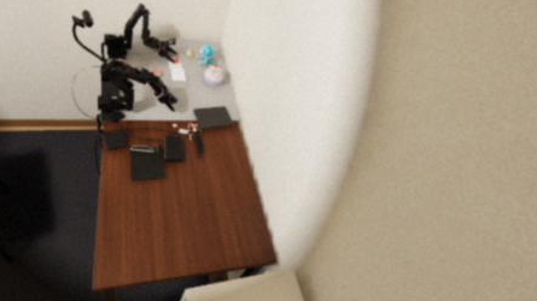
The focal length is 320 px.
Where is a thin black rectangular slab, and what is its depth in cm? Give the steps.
Location: (140, 169)
Edges: (130, 163), (164, 161)
Size in pixels = sqrt((164 - 130)^2 + (163 - 161)^2) = 34 px
True size ≈ 11.5 cm
Depth = focal length * true size / size in pixels = 320 * 11.5 / 34 = 108.2 cm
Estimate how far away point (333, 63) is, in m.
0.784
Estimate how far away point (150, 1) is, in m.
1.542
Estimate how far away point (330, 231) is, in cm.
78.6
